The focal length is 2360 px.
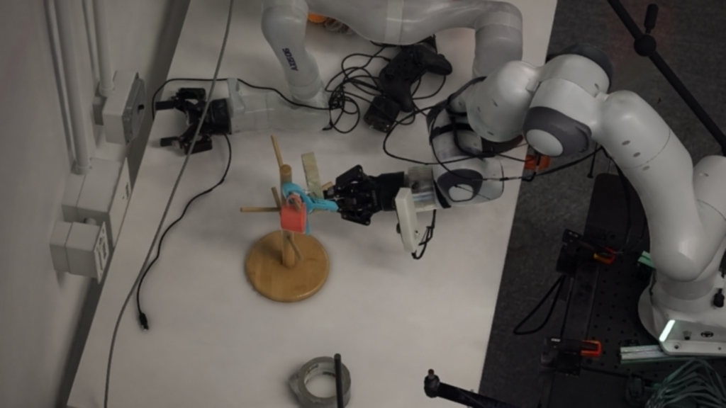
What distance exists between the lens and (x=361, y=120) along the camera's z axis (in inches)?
190.28

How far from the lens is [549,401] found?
439.3 cm

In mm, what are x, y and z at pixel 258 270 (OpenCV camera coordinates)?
(-205, 131, 4620)

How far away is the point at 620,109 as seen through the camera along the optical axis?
3.990m

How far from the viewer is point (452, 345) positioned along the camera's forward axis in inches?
179.19

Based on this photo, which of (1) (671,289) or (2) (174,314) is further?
(2) (174,314)

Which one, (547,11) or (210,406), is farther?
(547,11)

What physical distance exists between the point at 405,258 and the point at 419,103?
0.375m

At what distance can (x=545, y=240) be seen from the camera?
5.546 meters

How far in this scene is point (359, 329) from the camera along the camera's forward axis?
4.569m

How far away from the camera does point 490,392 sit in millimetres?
5328

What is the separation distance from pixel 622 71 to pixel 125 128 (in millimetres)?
1777

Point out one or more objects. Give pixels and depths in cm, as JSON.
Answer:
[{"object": "black cable", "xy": [144, 318], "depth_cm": 456.4}, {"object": "wooden stand", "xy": [269, 262], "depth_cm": 463.0}, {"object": "black game controller", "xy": [400, 69], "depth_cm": 484.2}, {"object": "black travel plug adapter", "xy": [371, 117], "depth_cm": 478.4}, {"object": "beige tape roll", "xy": [315, 183], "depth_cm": 441.0}]

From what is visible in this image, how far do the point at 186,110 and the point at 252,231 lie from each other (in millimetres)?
302

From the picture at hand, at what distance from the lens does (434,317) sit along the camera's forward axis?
458.4 cm

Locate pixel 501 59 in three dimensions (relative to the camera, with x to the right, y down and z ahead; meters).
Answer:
(0.267, -0.280, 4.555)

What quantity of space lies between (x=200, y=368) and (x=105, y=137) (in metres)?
0.478

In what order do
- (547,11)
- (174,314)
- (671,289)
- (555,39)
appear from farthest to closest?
(555,39)
(547,11)
(174,314)
(671,289)
